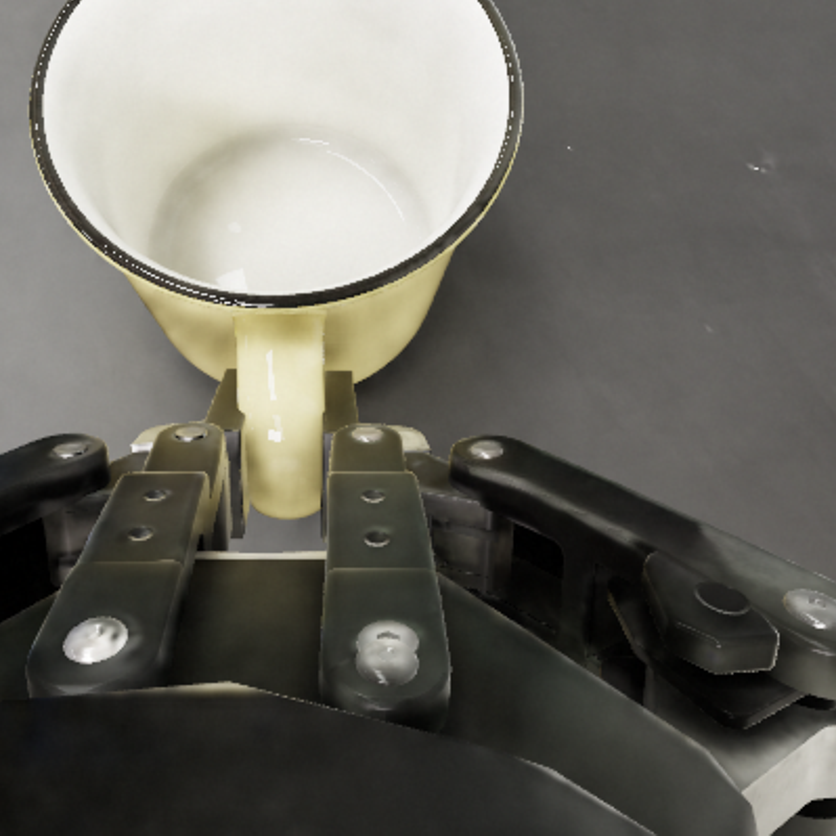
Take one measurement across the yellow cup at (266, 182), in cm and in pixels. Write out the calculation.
Physical span ~ 9.3 cm
Opposite edges: (38, 54), (440, 280)
Apparent span = sqrt((440 - 38)**2 + (280 - 54)**2) = 461 px
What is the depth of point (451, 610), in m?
0.081
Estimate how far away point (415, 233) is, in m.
0.221
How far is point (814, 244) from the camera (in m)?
0.233
